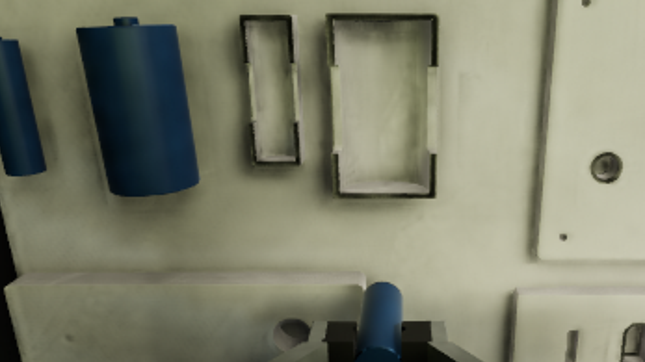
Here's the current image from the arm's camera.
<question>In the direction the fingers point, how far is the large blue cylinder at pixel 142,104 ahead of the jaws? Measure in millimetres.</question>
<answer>Roughly 29 millimetres ahead of the tips.</answer>
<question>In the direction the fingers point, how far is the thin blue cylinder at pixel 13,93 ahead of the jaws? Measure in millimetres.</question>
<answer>Roughly 49 millimetres ahead of the tips.</answer>
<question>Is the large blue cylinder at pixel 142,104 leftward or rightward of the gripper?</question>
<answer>Should be left.</answer>
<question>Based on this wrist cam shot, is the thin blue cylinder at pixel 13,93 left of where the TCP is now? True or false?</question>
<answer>True</answer>
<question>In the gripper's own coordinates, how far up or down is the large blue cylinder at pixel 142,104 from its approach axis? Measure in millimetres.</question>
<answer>The gripper should go 75 millimetres up.</answer>
